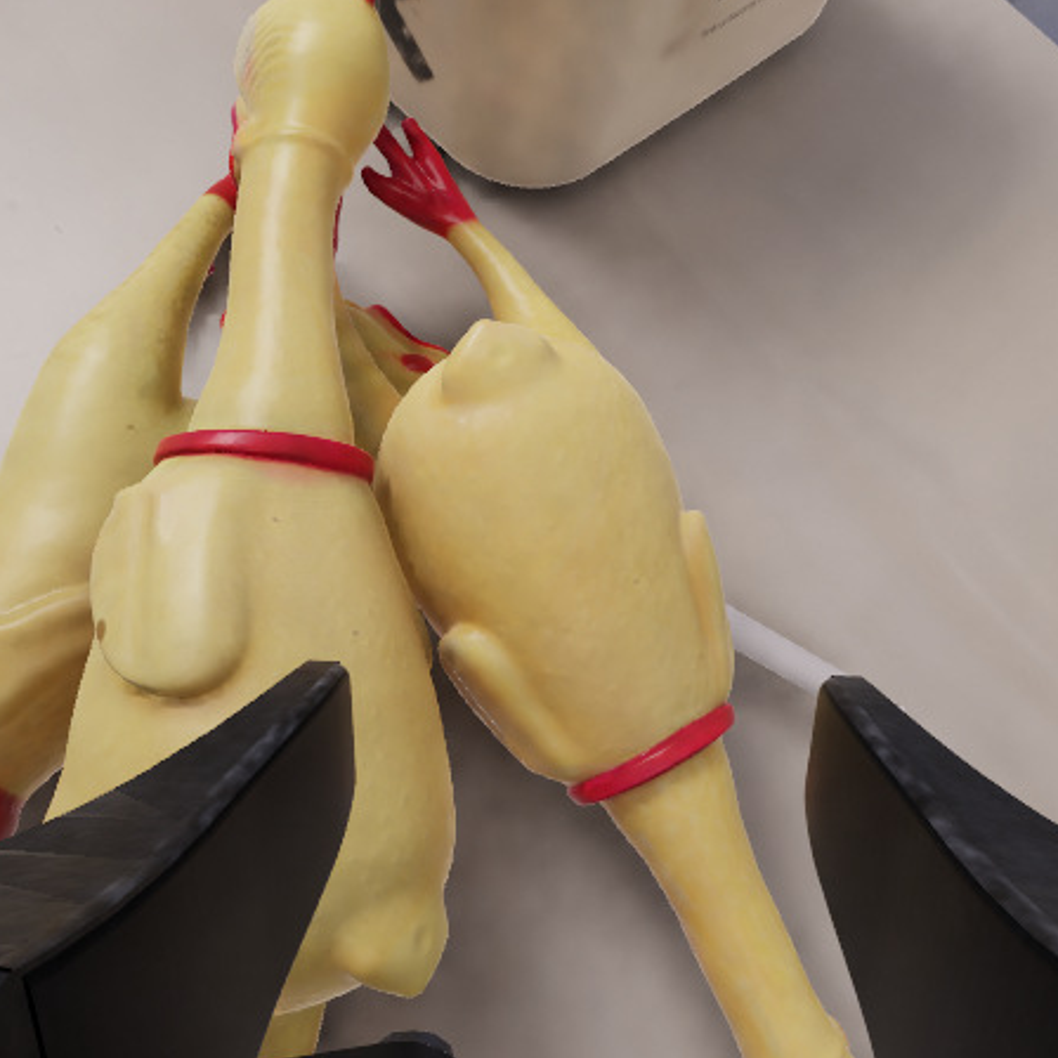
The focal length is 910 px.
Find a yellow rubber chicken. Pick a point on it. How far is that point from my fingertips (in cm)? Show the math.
Where the fingertips would meet: pixel (582, 733), depth ≈ 12.5 cm
Yellow rubber chicken: pixel (634, 707), depth ≈ 22.3 cm
Forward = object depth - fingertip depth = 22.3 - 12.5 = 9.8 cm
Right of the fingertips ≈ 1.1 cm
Down from the fingertips ≈ 1.7 cm
Distance = sqrt(forward^2 + right^2 + down^2) = sqrt(9.8^2 + 1.1^2 + 1.7^2) = 10.0 cm
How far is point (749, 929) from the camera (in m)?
0.230
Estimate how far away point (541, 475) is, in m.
0.215
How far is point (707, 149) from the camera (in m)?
0.401
